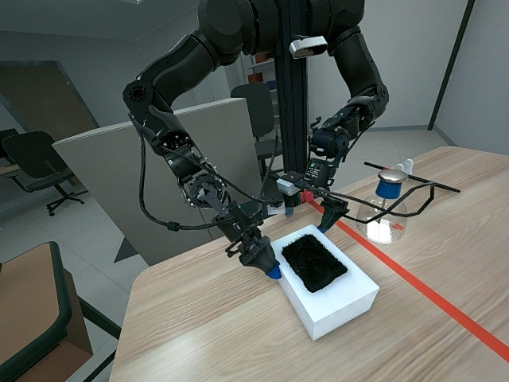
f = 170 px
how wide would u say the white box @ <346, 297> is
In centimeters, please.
13 centimeters

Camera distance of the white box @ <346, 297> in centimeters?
25 centimeters

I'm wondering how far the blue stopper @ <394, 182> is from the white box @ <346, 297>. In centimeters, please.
23 centimeters

